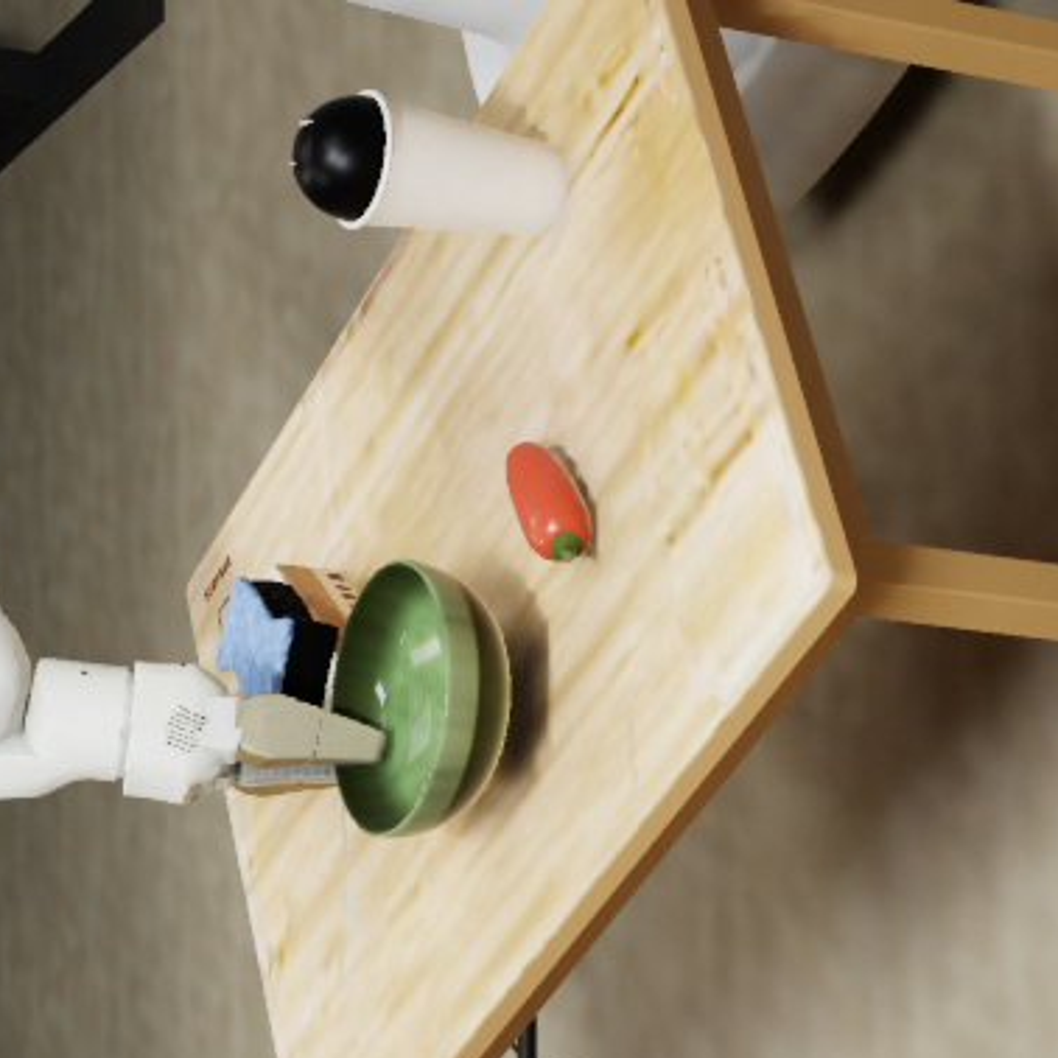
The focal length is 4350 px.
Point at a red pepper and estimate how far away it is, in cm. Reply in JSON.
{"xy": [544, 482], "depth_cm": 289.5}
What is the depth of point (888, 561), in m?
2.703
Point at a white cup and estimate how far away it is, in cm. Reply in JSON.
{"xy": [491, 177], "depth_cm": 294.4}
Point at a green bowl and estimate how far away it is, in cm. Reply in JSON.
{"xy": [429, 698], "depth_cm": 299.2}
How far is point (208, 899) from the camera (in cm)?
459.3
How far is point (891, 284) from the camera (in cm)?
346.5
